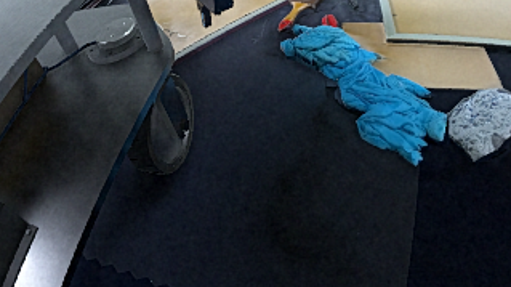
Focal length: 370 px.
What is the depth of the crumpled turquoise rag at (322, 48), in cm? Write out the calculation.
Real size: about 16.5 cm
Edge pixels: (280, 48), (360, 48)
Size in pixels = 360 - 280 = 80 px
Distance from the camera = focal length * real size / size in pixels = 370 * 16.5 / 80 = 76.3 cm
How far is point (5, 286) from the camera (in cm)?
25.2
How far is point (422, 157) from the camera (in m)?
0.584
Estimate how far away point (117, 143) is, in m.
0.335
